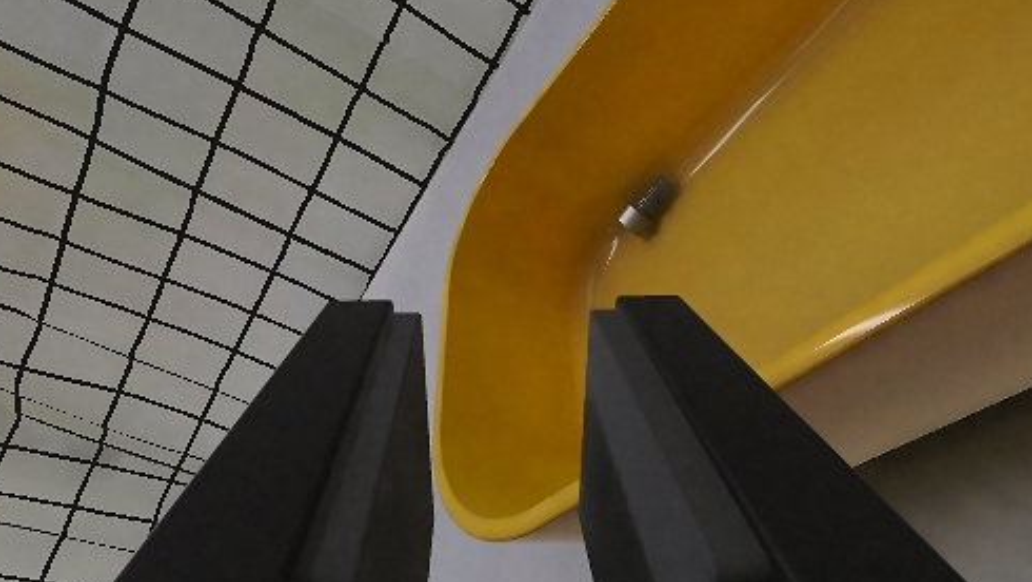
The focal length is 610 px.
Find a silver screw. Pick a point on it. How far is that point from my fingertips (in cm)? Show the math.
Where the fingertips would meet: pixel (506, 421), depth ~ 6.7 cm
Silver screw: pixel (662, 188), depth ~ 23.3 cm
Ahead = object depth - fingertip depth = 23.3 - 6.7 = 16.6 cm
Right of the fingertips ~ 5.9 cm
Down from the fingertips ~ -6.5 cm
Distance = sqrt(ahead**2 + right**2 + down**2) = sqrt(16.6**2 + 5.9**2 + (-6.5)**2) = 18.8 cm
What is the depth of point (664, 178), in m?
0.233
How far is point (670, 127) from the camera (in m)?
0.228
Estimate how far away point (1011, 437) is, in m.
0.122
